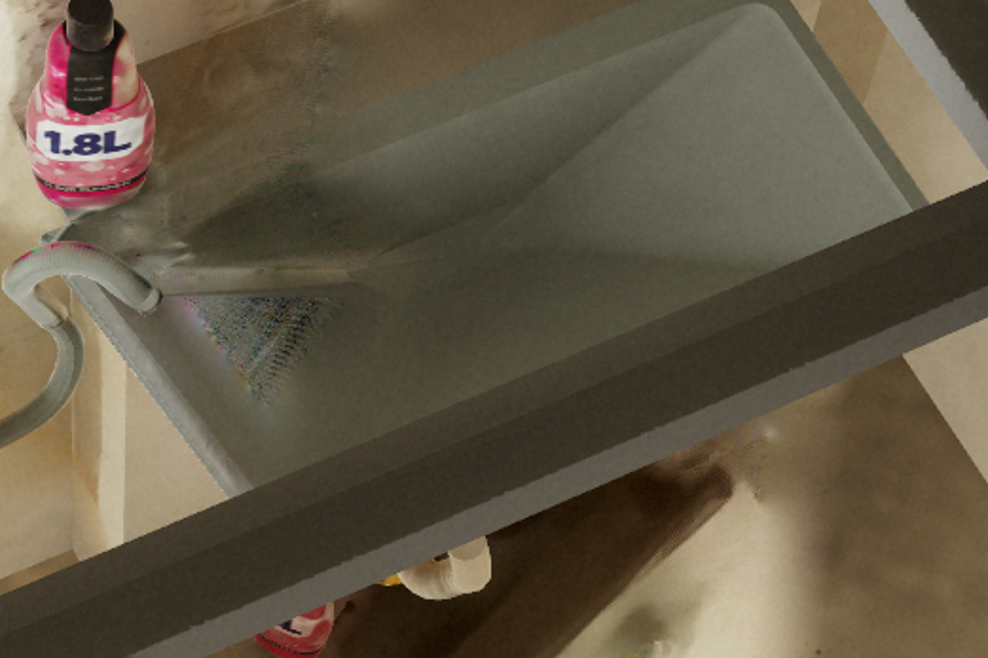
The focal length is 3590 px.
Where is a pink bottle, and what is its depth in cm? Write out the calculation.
Pixel: (69, 103)
Edges: (27, 113), (153, 113)
Size in pixels = 153 - 27 = 126 px
Physical size ≈ 11.6 cm
Distance = focal length · physical size / size in pixels = 3590 · 11.6 / 126 = 330.5 cm
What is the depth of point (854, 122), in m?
3.500
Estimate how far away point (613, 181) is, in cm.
358.7
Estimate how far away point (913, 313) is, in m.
1.540
